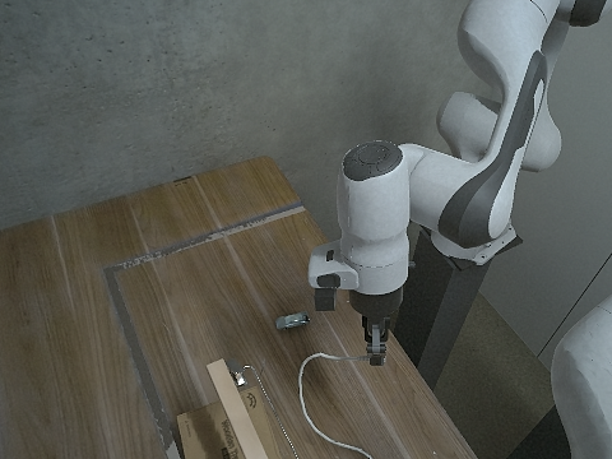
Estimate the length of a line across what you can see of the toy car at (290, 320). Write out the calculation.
Physical span ≈ 6.7 cm
Opposite edges: (276, 324), (308, 317)
Span in the image = sqrt((308 - 276)^2 + (324 - 317)^2) = 33 px
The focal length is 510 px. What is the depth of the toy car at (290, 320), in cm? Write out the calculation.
Distance from the camera = focal length * physical span / span in the image = 510 * 6.7 / 33 = 103.5 cm
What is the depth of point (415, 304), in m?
1.458
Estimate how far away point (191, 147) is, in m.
1.291
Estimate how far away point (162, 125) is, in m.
1.207
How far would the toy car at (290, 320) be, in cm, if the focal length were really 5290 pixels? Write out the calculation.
Distance from the camera = focal length * physical span / span in the image = 5290 * 6.7 / 33 = 1074.0 cm
